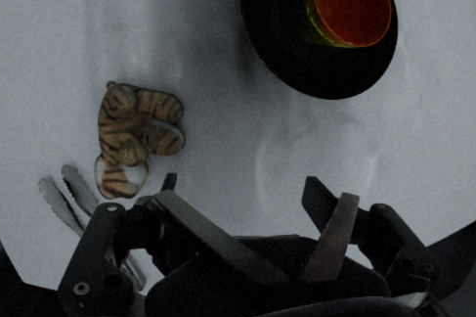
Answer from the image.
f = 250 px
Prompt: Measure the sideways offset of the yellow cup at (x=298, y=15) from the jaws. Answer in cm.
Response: 5.9 cm right

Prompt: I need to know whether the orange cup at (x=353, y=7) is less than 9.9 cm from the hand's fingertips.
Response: no

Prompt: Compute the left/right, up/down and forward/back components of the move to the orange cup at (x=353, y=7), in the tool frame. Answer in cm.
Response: 12.1 cm right, 14.3 cm up, 7.1 cm forward

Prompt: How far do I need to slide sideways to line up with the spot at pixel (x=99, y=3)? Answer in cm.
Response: 15.2 cm left

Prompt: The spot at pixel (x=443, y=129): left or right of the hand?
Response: right

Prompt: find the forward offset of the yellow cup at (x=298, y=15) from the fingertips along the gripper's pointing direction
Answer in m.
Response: 0.066 m

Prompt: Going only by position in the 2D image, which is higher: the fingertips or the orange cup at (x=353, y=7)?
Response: the orange cup at (x=353, y=7)

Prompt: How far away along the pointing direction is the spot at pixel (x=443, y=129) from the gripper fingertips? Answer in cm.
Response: 13.1 cm

